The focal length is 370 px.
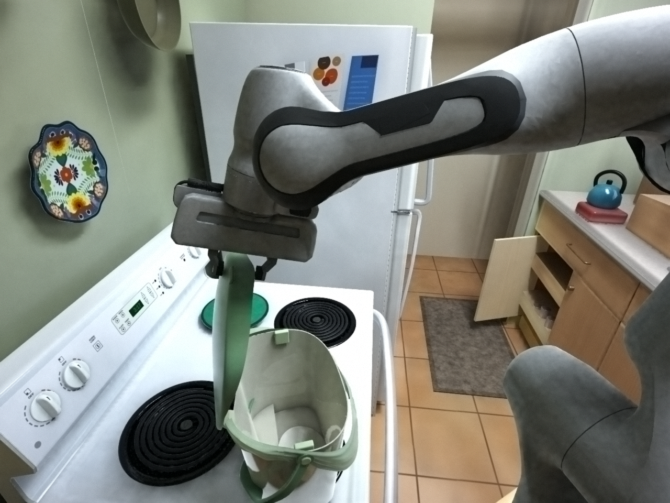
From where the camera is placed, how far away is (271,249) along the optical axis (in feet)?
1.762

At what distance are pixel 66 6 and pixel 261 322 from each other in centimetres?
88.4

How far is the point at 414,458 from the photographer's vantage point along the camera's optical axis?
5.531 ft

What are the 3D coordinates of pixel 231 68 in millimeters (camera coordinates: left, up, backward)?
(332, 583, -1177)

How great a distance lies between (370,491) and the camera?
1552 mm

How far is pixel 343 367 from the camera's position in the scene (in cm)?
95.4

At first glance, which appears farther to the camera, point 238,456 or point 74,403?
point 238,456

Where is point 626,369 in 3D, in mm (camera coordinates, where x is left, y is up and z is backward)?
(-1099, -442, -1387)

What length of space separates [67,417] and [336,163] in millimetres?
675

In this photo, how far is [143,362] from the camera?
945 millimetres

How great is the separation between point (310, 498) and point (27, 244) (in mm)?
734

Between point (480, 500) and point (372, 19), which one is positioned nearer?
point (480, 500)

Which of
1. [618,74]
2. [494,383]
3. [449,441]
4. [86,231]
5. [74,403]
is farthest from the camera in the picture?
[494,383]

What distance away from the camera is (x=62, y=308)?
84.6 cm

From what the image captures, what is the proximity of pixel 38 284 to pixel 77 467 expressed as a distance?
376 millimetres

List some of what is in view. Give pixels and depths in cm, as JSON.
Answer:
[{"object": "heating element", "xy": [183, 426], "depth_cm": 78.3}, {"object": "oven door handle", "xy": [391, 417], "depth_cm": 89.8}, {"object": "refrigerator door", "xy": [405, 219], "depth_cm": 135.8}, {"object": "decorative wall plate", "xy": [78, 165], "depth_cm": 81.7}, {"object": "blue kettle", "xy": [596, 195], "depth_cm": 170.3}]

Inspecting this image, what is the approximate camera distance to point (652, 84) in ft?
0.996

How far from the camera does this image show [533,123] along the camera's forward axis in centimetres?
32.8
